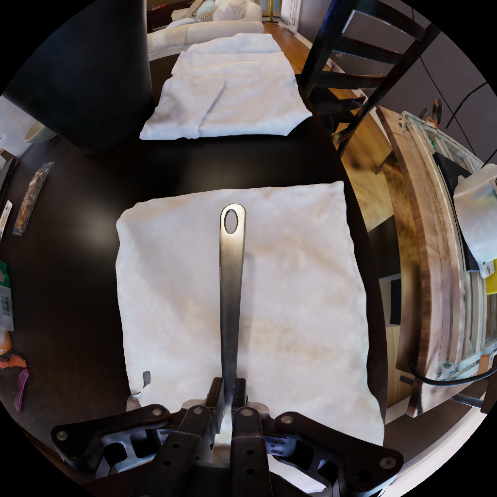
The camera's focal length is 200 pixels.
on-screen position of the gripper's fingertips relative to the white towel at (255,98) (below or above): Below.
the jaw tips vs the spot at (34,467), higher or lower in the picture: Higher.
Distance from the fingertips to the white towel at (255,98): 36.2 centimetres.
